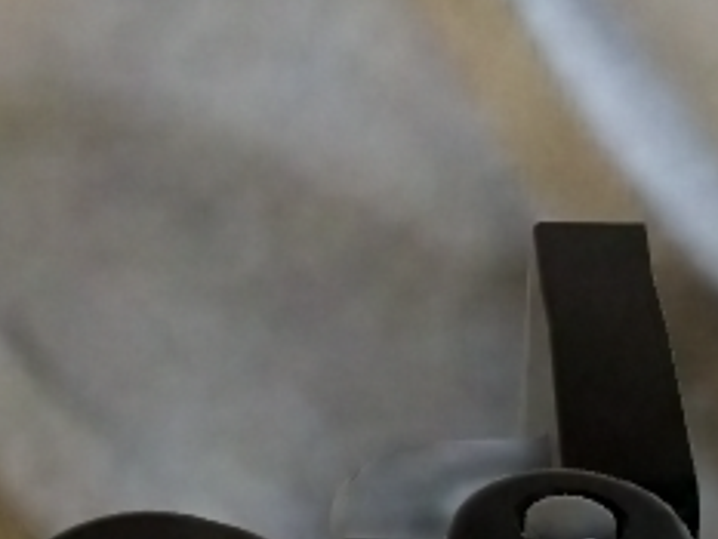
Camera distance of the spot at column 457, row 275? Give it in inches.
About 7.8 inches.
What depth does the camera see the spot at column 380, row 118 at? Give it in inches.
About 7.7 inches.
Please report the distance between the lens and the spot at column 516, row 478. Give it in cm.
About 12.6 centimetres.
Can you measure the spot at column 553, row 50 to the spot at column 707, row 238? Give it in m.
About 0.018 metres.
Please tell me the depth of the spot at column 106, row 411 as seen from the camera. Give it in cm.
About 20.3 centimetres.
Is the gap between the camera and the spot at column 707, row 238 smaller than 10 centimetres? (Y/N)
N.
